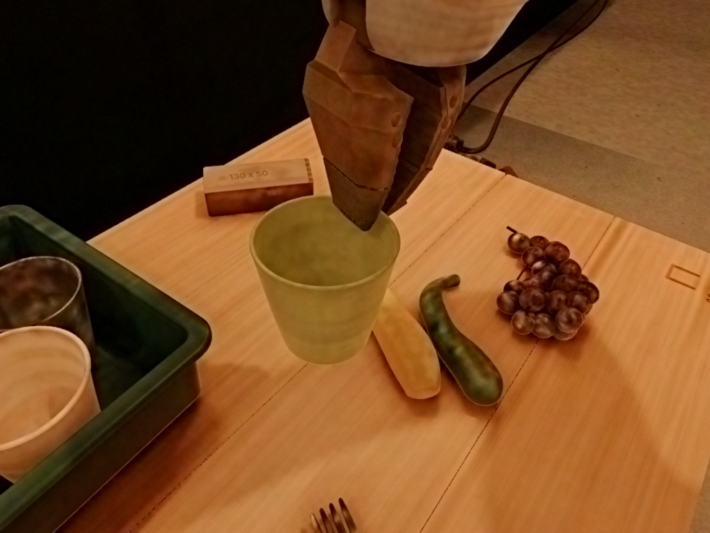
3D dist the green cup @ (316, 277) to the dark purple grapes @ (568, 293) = 0.273 m
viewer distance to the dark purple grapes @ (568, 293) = 0.493 m
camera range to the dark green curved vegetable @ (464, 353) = 0.435 m
